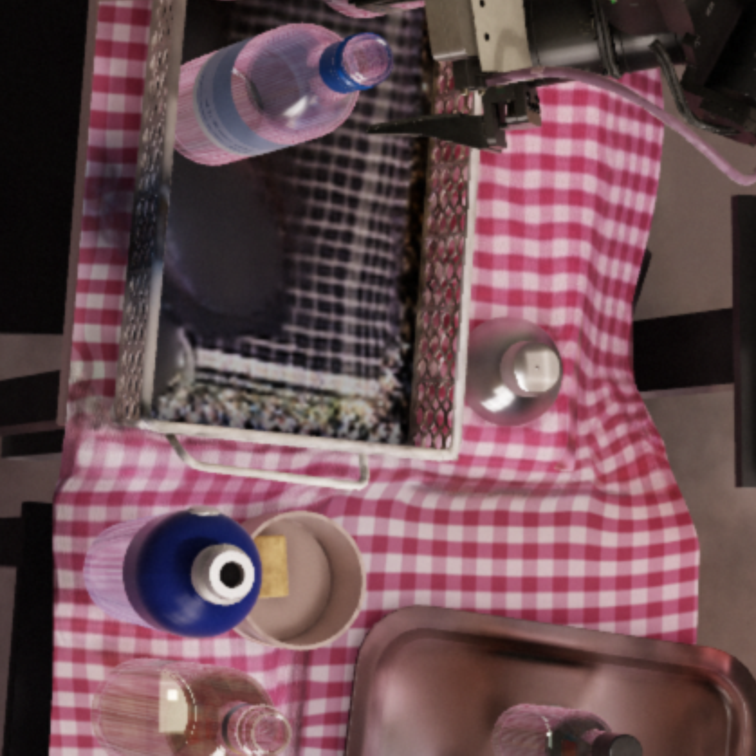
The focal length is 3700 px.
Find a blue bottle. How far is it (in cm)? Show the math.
Pixel: (156, 569)
Edges: (172, 512), (172, 635)
Size in the image = 635 - 512 = 123 px
True size ≈ 7.7 cm
Depth = focal length × true size / size in the image = 3700 × 7.7 / 123 = 231.6 cm
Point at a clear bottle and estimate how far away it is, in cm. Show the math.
Pixel: (260, 94)
Edges: (261, 34), (298, 144)
Size in the image = √((298 - 261)² + (144 - 34)²) = 116 px
True size ≈ 7.3 cm
Depth = focal length × true size / size in the image = 3700 × 7.3 / 116 = 232.8 cm
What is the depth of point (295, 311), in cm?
252.5
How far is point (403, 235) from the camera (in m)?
2.553
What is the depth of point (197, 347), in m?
2.503
